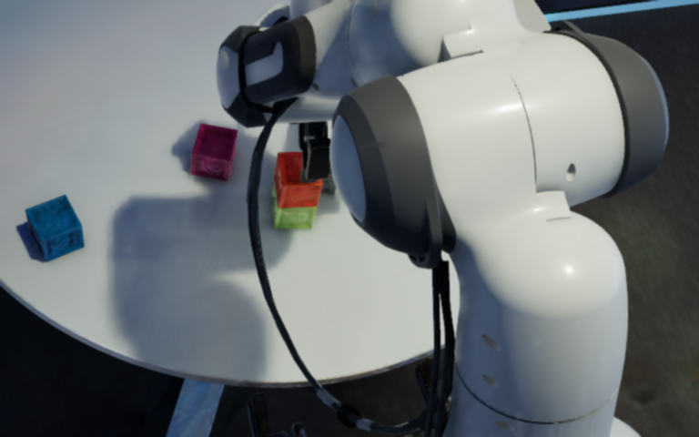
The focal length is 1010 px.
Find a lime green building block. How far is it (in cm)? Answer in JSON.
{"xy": [298, 214], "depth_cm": 137.0}
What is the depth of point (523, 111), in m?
0.600
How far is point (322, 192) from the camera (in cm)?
143.4
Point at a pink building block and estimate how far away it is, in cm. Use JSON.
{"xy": [212, 146], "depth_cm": 138.6}
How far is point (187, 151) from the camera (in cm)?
143.5
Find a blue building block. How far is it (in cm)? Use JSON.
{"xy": [65, 235], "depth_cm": 128.9}
